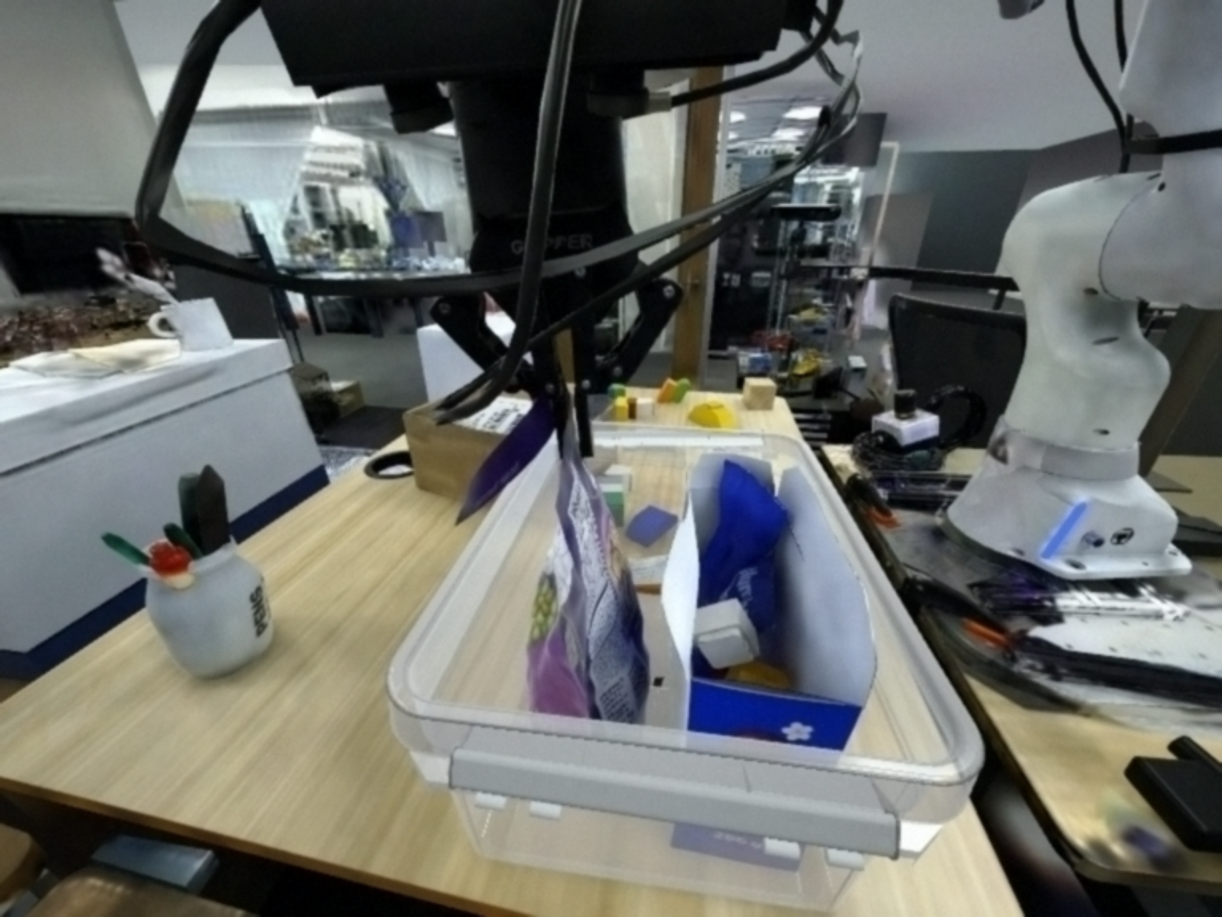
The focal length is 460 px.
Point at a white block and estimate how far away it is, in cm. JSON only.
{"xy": [713, 634], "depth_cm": 27.7}
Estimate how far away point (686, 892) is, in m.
0.25
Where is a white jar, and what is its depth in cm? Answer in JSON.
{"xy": [188, 631], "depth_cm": 33.3}
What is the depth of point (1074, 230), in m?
0.45
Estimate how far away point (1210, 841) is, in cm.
29.4
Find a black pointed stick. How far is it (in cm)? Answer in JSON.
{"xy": [207, 516], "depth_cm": 33.4}
